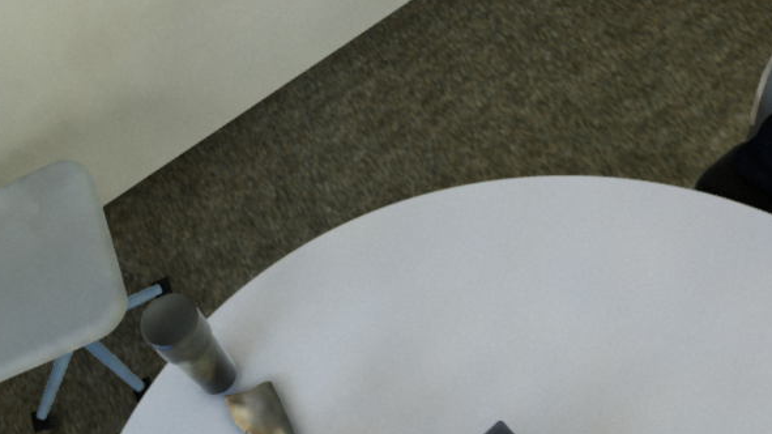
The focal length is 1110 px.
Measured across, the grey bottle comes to 8 cm.
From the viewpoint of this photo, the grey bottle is 158 cm away.
